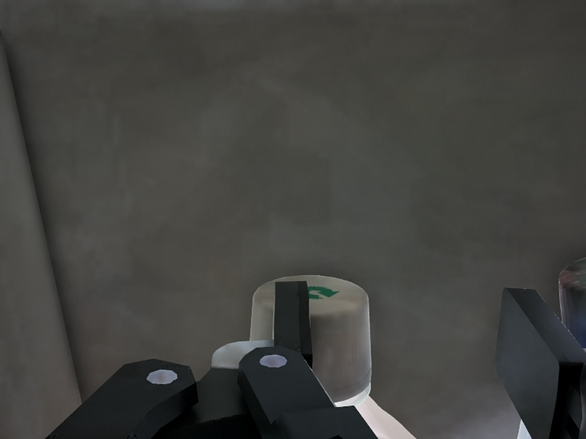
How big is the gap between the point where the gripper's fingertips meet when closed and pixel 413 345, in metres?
0.063

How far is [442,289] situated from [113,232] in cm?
10.5

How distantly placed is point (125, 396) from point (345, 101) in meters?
0.124

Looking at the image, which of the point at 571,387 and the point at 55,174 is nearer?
the point at 571,387

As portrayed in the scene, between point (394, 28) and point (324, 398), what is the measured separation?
127 millimetres

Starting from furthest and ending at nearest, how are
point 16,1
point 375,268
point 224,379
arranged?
point 375,268
point 16,1
point 224,379

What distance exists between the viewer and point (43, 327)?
20.9cm

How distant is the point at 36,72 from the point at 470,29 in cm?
12.6

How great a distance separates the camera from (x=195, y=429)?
113 millimetres

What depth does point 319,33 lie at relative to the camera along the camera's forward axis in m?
0.203

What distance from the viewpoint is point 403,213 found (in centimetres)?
21.7

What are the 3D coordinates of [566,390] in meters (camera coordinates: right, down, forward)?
(0.051, 0.032, 0.131)

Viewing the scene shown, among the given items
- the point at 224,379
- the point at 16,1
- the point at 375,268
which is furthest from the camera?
the point at 375,268

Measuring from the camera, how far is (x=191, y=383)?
11.4 centimetres

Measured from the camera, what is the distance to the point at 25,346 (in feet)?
0.641

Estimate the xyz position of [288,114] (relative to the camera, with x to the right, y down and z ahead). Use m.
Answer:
(-0.001, -0.031, 0.209)

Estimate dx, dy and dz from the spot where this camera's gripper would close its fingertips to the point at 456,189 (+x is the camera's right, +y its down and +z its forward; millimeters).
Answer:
(24, -33, 45)

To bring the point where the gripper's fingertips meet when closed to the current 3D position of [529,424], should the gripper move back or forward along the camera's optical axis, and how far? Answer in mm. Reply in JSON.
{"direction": "back", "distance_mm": 25}

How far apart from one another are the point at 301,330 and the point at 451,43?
107 millimetres

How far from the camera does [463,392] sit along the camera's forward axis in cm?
23.4

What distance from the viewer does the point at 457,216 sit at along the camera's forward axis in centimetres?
21.8

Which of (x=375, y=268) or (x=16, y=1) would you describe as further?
(x=375, y=268)

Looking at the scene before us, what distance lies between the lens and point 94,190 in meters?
0.215

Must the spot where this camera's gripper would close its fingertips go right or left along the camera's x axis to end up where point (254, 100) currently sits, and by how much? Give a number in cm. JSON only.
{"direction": "left", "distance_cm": 3.7}

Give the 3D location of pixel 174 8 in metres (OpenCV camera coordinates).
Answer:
(-0.034, -0.060, 0.201)

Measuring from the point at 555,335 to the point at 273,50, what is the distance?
0.368 feet

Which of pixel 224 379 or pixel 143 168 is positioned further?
pixel 143 168
